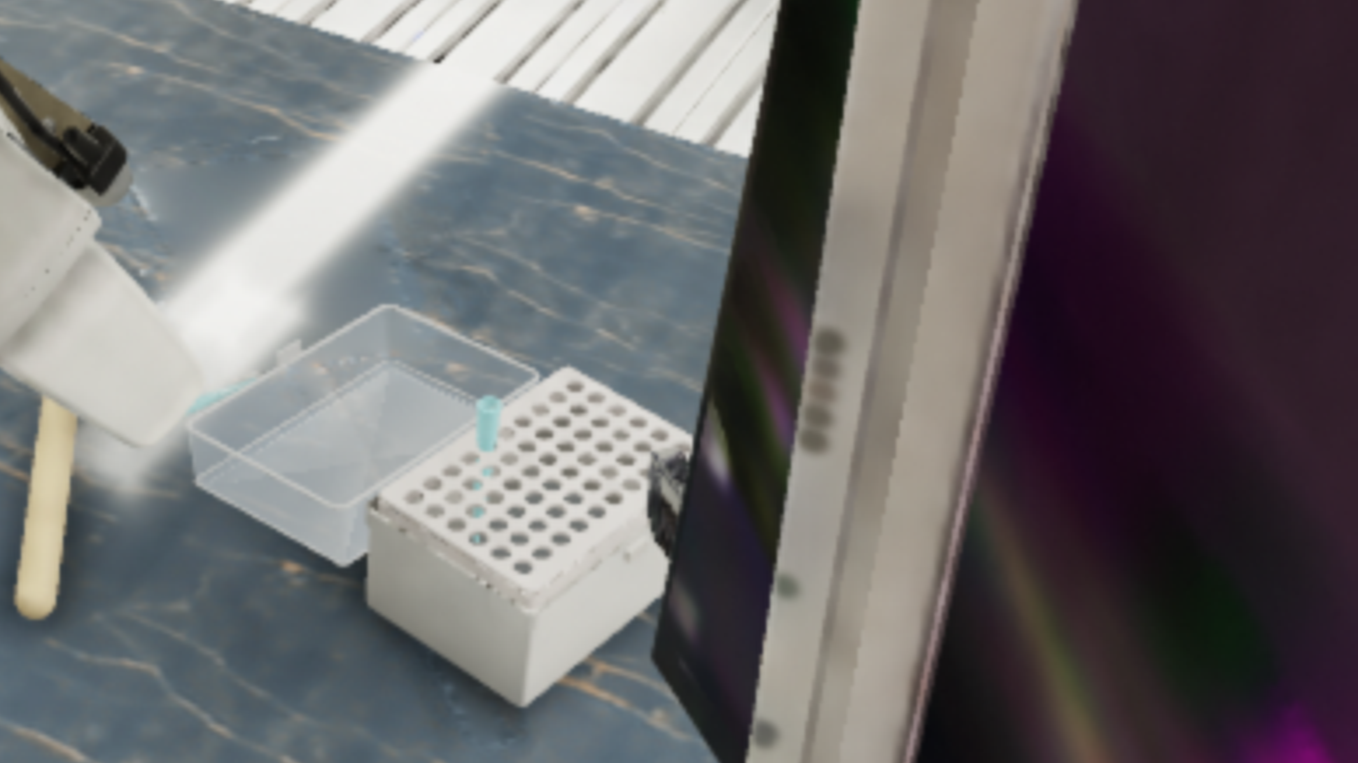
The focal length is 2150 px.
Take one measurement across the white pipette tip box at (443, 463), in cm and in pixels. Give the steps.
Physical span ≈ 18.9 cm
Edges: (277, 353), (650, 602)
Span in pixels = √((650 − 277)² + (602 − 353)²) = 448 px
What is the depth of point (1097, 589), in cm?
38.3
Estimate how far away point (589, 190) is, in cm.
107.3
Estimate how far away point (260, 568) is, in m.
0.838
